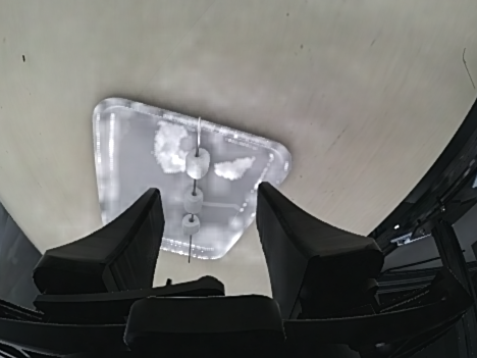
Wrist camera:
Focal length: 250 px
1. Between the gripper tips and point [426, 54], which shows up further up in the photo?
Point [426, 54].
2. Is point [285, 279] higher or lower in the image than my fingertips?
Lower.
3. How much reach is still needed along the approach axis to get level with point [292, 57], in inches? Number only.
3.3
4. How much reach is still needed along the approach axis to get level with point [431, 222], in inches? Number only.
4.4
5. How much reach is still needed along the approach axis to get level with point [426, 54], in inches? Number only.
2.4
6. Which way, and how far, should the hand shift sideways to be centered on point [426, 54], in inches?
7.3 to the right
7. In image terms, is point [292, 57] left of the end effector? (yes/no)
No.
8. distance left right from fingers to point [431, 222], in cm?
36.7 to the right
